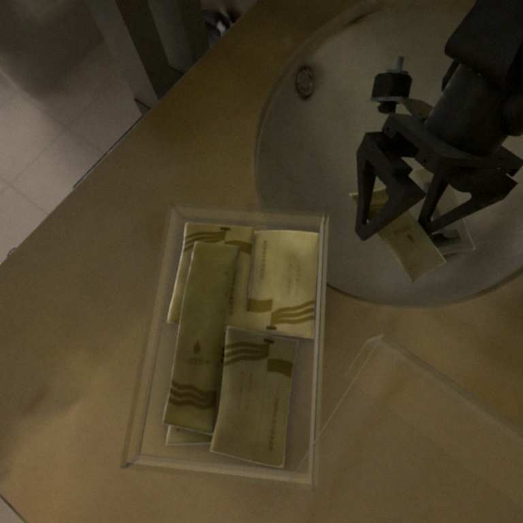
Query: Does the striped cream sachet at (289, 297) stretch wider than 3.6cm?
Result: Yes.
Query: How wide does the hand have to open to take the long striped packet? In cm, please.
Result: 4.1cm.
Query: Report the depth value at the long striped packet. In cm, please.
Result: 31.9cm.
